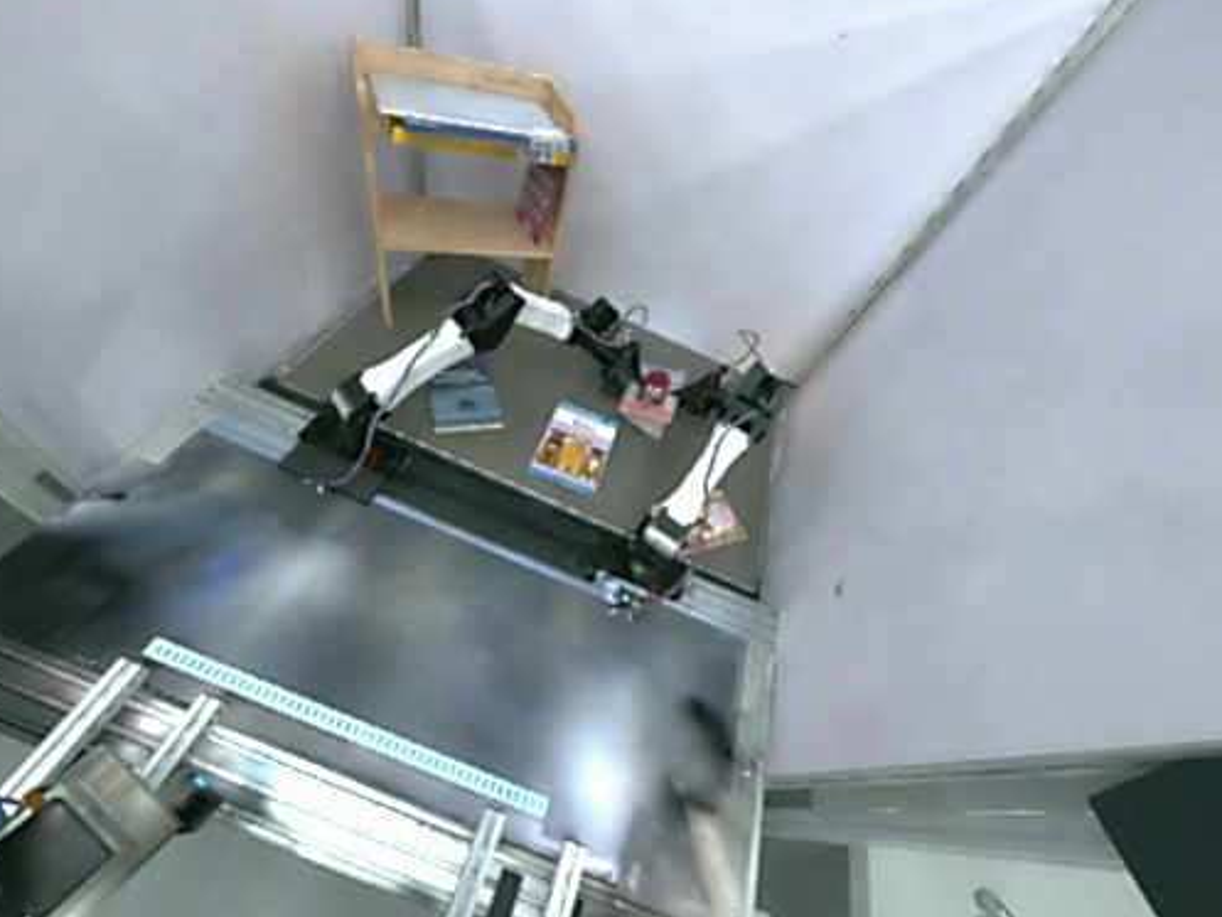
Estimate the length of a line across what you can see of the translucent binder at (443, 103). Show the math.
Physical size: about 32.3 cm
Edges: (374, 92), (553, 121)
Size in pixels = sqrt((553 - 374)^2 + (121 - 92)^2) = 181 px
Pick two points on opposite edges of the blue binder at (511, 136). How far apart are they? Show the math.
Physical size: about 31.7 cm
Edges: (401, 123), (580, 145)
Size in pixels = sqrt((580 - 401)^2 + (145 - 123)^2) = 180 px
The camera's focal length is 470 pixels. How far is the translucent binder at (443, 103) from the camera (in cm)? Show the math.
Distance = focal length * physical size / size in pixels = 470 * 32.3 / 181 = 83.9 cm
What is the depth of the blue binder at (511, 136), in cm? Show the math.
Distance = focal length * physical size / size in pixels = 470 * 31.7 / 180 = 82.8 cm
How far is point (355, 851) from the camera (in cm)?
60.6
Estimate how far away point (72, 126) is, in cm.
57.6
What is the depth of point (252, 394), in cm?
94.0
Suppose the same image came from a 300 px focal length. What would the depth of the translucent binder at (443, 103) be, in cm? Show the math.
Distance = focal length * physical size / size in pixels = 300 * 32.3 / 181 = 53.5 cm
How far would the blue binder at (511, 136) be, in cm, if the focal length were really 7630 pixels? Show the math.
Distance = focal length * physical size / size in pixels = 7630 * 31.7 / 180 = 1343.7 cm
